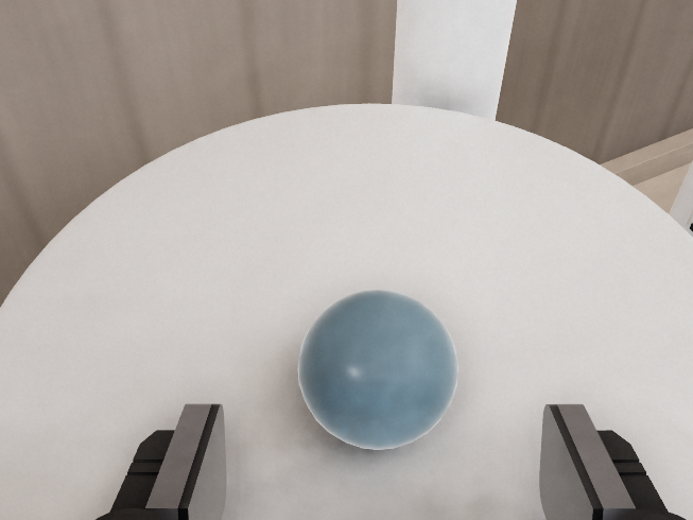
Prompt: Estimate the camera's range to the surface at column 384, row 287.
Response: 226mm

Prompt: Would you say the surface at column 235, row 317 sits under 100mm away from the camera? Write 1 for yes and 0 for no.
Response: 0

Prompt: What's the distance to the surface at column 325, row 463 from the camera position?
Response: 202mm

Prompt: Which of the surface at column 124, row 187 and the surface at column 0, row 159 is the camera farther from?
Response: the surface at column 0, row 159

